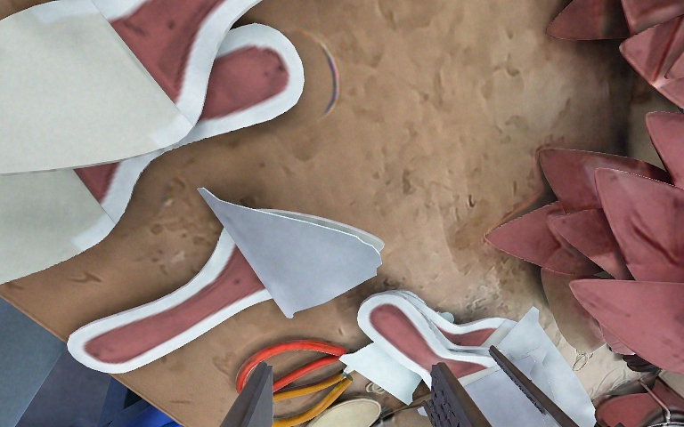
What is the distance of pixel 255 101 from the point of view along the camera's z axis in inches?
8.19

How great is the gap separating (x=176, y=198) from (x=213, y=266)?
5.8 cm

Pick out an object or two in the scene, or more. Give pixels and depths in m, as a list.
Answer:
- insole [128, 342]: 0.248 m
- scissors [310, 345]: 0.304 m

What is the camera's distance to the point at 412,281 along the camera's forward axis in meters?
0.324

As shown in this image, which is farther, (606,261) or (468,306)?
(468,306)

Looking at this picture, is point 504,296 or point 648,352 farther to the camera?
point 504,296

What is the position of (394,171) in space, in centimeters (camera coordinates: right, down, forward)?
(4.4, -3.6, 27.0)

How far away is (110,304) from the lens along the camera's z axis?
24.3cm

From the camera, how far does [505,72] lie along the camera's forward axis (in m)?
0.265

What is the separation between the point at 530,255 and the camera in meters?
0.324

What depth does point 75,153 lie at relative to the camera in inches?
5.62

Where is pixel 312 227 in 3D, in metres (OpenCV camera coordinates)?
(-0.018, 0.009, 0.197)

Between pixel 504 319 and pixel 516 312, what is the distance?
47 millimetres

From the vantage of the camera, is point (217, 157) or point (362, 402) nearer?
point (217, 157)

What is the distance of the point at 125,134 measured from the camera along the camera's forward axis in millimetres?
159

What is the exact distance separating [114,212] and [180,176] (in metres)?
0.047

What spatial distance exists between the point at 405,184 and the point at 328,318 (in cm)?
14.7

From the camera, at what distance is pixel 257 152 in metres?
0.232
